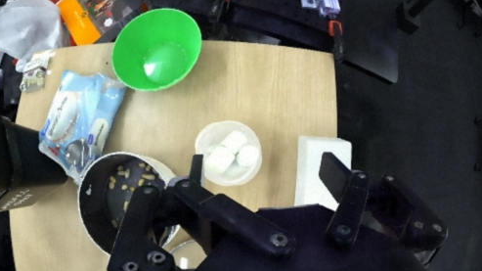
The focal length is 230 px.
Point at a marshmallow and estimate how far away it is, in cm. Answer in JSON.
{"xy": [218, 164], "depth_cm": 30.5}
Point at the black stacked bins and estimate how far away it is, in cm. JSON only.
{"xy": [33, 180], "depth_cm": 26.6}
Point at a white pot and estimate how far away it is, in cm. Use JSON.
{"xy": [92, 209], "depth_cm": 32.5}
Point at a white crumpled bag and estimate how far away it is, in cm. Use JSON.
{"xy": [11, 23], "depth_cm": 42.1}
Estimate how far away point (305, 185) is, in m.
0.311
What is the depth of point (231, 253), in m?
0.072
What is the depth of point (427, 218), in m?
0.070
